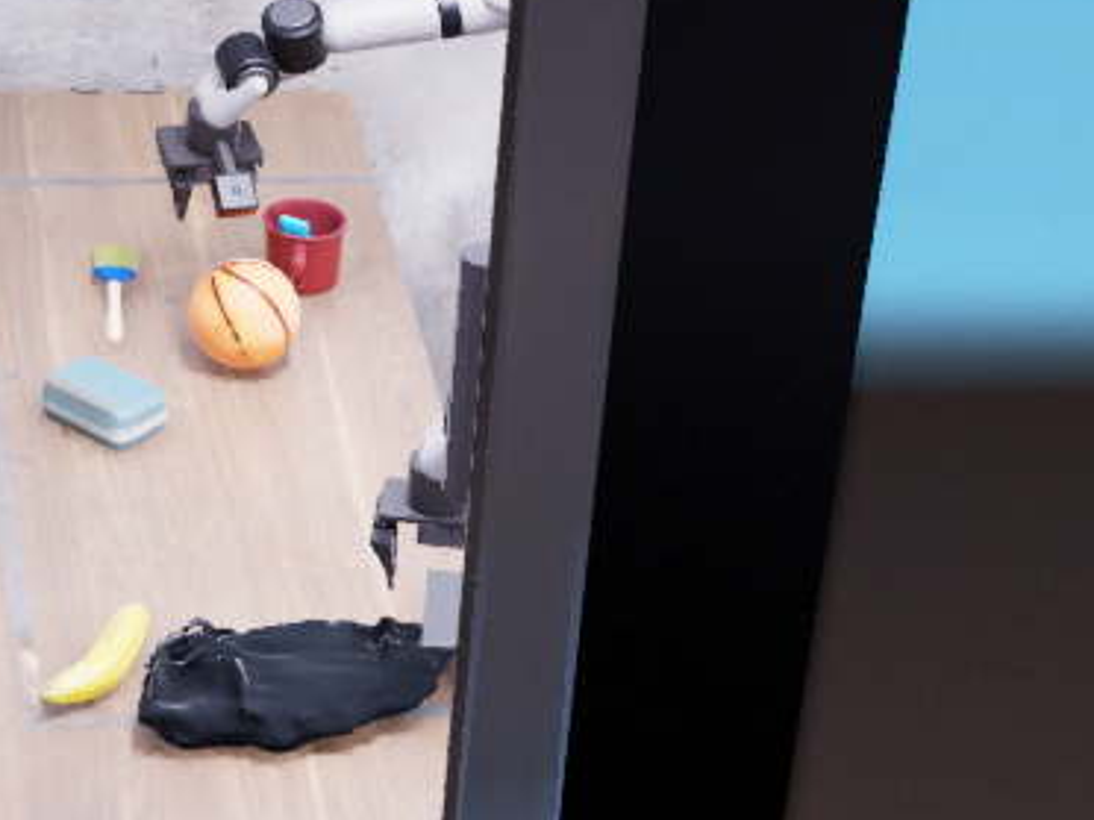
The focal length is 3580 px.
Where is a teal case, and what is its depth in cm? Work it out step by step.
Location: (89, 412)
Endpoints: (47, 376), (161, 431)
Apparent span = sqrt((161 - 47)^2 + (431 - 376)^2) = 127 px
True span: about 12.7 cm
Distance from the camera = focal length * true span / apparent span = 3580 * 12.7 / 127 = 358.0 cm
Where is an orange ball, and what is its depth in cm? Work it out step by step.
Location: (239, 307)
Endpoints: (188, 313), (299, 313)
Apparent span = 299 - 188 = 111 px
True span: about 11.6 cm
Distance from the camera = focal length * true span / apparent span = 3580 * 11.6 / 111 = 374.1 cm
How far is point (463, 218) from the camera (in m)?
4.539
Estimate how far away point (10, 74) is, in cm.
427.4
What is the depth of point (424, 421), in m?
3.816
